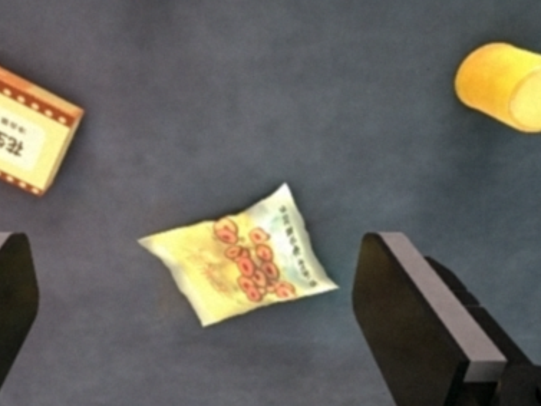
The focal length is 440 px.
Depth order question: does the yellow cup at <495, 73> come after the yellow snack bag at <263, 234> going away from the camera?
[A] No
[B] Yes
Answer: A
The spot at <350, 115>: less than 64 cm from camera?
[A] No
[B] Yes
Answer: B
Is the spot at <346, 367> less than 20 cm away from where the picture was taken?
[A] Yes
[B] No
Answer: B
